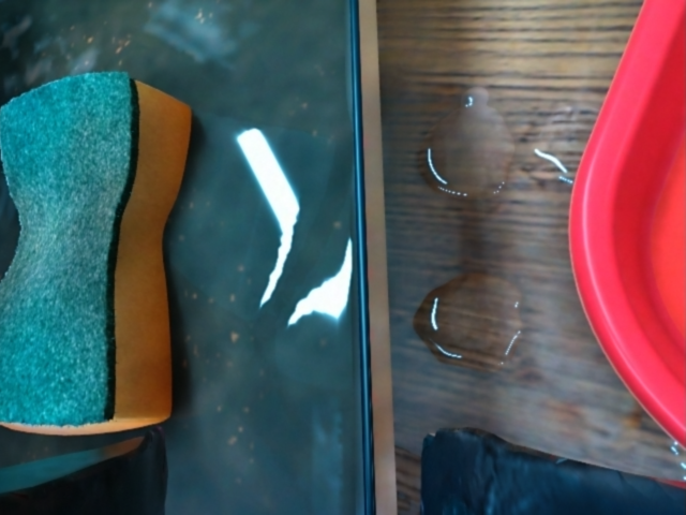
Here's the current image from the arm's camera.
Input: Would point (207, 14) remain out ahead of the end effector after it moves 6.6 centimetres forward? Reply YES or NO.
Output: YES
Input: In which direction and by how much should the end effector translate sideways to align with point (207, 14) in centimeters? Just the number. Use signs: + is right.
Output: -2.3
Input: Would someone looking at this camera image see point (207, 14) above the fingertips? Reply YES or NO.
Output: YES
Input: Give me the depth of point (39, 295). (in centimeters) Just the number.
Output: 13.4
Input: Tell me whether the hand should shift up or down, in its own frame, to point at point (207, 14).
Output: up
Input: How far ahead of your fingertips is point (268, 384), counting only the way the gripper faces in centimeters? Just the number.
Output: 4.6
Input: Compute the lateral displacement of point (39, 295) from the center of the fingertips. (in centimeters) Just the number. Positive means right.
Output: -6.4
